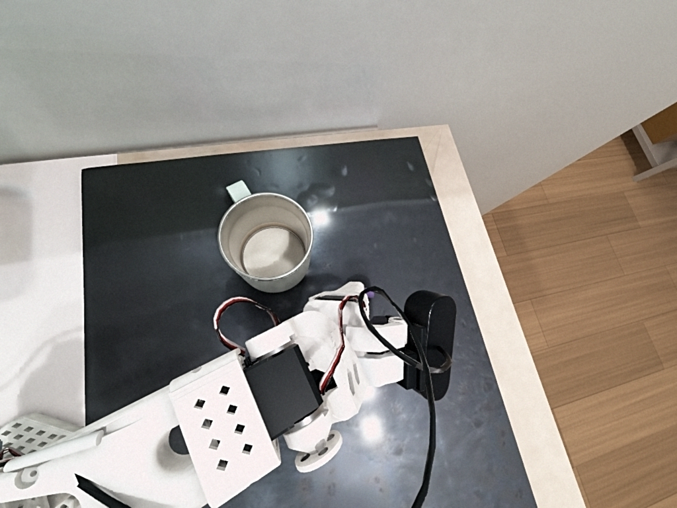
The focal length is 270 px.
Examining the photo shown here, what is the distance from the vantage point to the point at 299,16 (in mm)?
235

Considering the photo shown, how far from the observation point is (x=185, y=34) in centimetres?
22.9

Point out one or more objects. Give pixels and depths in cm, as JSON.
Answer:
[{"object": "grey-green cup", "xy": [270, 223], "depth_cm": 32.5}]

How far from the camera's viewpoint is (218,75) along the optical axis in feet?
0.891

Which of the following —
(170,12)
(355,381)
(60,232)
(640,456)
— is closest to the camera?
(355,381)

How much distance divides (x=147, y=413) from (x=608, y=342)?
1741 mm

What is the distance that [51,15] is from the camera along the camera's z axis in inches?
7.81

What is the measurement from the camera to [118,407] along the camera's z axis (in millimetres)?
276

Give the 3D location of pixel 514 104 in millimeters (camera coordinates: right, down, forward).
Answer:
(280, -238, 425)

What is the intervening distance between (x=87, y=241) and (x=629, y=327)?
1.935 m

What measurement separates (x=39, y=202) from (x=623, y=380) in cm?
192.7

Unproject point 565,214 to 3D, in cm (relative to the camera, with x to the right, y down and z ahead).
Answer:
(115.6, -20.0, 135.7)

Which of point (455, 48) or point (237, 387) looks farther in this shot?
point (455, 48)

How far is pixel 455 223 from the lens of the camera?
0.392 meters

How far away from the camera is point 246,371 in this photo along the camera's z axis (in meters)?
0.118

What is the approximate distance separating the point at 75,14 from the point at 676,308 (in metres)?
2.218

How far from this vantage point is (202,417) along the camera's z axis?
107 mm

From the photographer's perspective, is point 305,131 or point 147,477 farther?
point 305,131
